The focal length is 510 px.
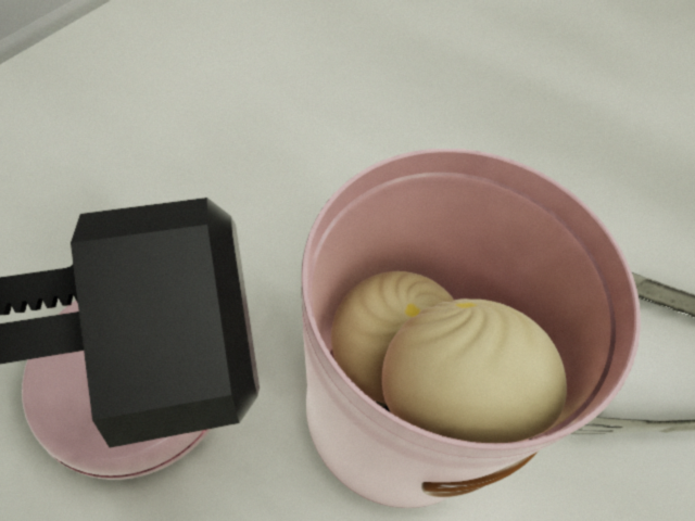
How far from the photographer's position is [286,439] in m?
0.278

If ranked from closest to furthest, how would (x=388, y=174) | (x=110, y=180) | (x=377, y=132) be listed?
(x=388, y=174), (x=110, y=180), (x=377, y=132)

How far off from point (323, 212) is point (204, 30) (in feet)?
1.182

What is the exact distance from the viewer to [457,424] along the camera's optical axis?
0.150 metres

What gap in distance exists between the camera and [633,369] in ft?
1.009

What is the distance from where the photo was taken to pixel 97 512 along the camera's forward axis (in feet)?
0.837

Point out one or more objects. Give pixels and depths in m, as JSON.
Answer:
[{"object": "pink container", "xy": [519, 230], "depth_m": 0.201}]

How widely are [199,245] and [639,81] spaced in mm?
451

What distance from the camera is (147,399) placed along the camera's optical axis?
0.124 meters

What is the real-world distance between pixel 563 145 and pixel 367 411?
332mm

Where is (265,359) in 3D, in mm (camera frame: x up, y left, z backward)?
(-59, 49, -300)

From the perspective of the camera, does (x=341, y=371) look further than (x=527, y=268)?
No

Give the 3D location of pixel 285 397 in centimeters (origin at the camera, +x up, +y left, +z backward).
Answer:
(-7.8, 3.6, -28.9)

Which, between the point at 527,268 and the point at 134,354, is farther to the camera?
the point at 527,268

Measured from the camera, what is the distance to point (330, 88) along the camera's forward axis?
419 mm

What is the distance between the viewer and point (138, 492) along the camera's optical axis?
26.1cm

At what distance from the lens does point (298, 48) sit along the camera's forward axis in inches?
17.43

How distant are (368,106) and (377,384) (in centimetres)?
26.7
